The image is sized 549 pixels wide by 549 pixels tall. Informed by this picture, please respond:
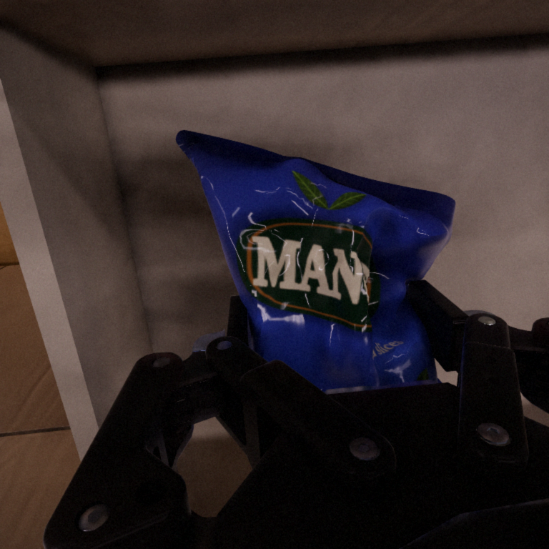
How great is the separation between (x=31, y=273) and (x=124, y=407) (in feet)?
0.282

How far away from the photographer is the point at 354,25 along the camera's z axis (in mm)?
171

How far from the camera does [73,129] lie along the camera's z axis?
0.176 m

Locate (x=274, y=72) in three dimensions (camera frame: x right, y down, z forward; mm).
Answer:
(0, -113, 216)

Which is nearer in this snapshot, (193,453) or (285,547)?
(285,547)

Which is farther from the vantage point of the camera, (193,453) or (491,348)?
(193,453)

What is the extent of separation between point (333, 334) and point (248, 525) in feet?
0.245

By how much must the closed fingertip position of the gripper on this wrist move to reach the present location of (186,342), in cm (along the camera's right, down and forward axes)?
(-8.3, 3.5, 9.3)

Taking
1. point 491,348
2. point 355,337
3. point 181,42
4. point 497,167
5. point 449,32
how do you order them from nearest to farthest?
point 491,348 < point 355,337 < point 181,42 < point 449,32 < point 497,167

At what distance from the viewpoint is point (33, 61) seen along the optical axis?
0.485ft

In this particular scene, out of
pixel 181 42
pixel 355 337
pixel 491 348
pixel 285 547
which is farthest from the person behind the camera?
pixel 181 42

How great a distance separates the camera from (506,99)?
0.748 feet

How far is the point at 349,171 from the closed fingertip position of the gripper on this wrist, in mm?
100

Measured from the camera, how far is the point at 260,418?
0.097 m

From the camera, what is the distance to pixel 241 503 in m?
0.071

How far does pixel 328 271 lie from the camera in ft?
0.431

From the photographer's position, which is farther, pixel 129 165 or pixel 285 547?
pixel 129 165

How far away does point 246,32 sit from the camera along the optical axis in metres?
0.168

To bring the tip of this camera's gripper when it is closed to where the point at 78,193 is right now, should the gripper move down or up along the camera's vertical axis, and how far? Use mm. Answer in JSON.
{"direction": "up", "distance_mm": 49}

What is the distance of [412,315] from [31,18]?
175mm

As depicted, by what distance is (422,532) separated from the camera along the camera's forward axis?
0.209ft

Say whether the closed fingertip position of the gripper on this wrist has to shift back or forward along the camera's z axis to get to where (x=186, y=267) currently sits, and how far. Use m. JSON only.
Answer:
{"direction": "forward", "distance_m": 0.076}

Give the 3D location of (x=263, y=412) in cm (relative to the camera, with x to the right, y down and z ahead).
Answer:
(-0.3, 3.5, 9.7)

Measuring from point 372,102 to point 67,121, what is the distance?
0.161 metres

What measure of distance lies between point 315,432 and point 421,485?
21 mm

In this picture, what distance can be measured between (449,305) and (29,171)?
15.8 cm

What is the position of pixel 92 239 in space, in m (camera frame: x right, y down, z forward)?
(-0.088, -0.017, 0.186)
